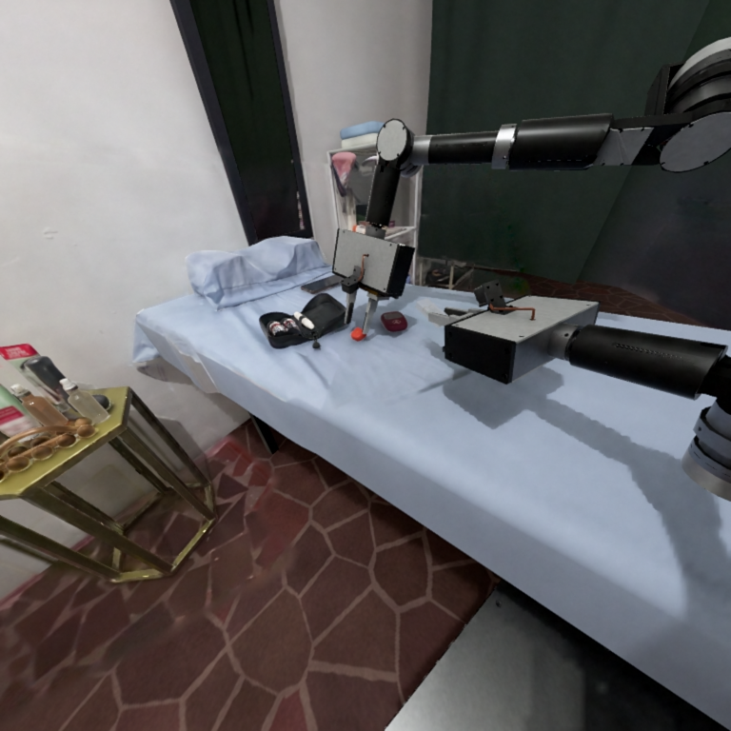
The spot at <192, 278> vs the black kit case at pixel <334, 311>, which is nearer the lens?

the black kit case at pixel <334, 311>

Find the real distance, not the image one, between the light blue pillow at pixel <225, 281> and the hexagonal stand at pixel <56, 503>.

0.63 m

camera to the light blue pillow at pixel <225, 281> distance pls

0.70 m

Need depth of the hexagonal stand at pixel <56, 503> from the camera.

0.55 m

I want the one farther from the camera, the spot at <518, 19> or the wooden roller massager at pixel <18, 458>.

the spot at <518, 19>

between the spot at <582, 112> and the translucent bottle at pixel <75, 400> which is further from camera

the spot at <582, 112>

